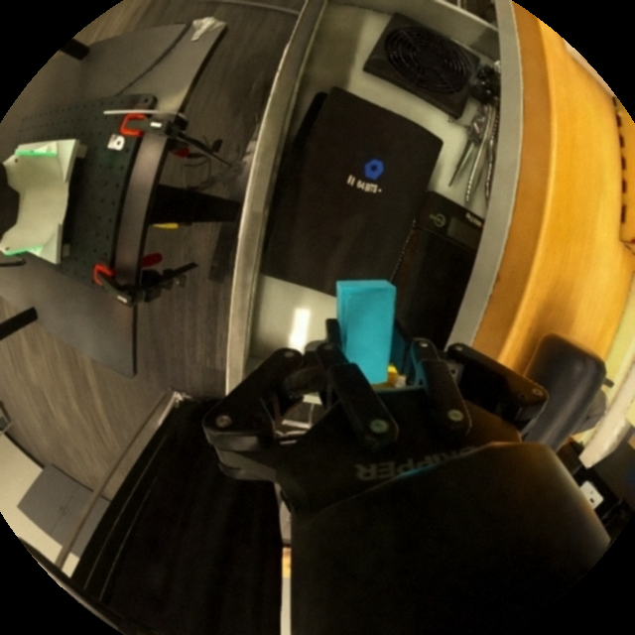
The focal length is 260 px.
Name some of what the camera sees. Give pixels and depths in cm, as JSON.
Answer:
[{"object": "black fan", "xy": [404, 60], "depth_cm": 18.1}, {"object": "black case", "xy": [356, 221], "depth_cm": 22.7}]

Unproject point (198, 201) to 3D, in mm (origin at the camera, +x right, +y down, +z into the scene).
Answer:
(-308, -300, 571)

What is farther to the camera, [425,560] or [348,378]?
[348,378]

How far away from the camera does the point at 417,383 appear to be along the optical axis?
10.2 centimetres

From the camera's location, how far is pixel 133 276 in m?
0.304

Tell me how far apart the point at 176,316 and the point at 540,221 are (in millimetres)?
1340

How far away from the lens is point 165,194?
40.9cm

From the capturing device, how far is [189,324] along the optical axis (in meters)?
1.166

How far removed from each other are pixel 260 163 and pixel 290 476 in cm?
20.0

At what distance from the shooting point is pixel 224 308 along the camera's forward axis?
113.8cm

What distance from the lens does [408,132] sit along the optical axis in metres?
0.191

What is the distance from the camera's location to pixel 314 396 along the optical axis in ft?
0.869

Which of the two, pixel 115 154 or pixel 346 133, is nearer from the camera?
pixel 346 133

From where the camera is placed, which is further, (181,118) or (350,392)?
(181,118)

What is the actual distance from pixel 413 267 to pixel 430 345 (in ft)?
0.503

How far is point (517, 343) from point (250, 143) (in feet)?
3.519

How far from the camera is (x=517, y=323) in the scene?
0.137 metres

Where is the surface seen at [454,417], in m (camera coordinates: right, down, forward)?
(0.042, 0.031, 0.067)
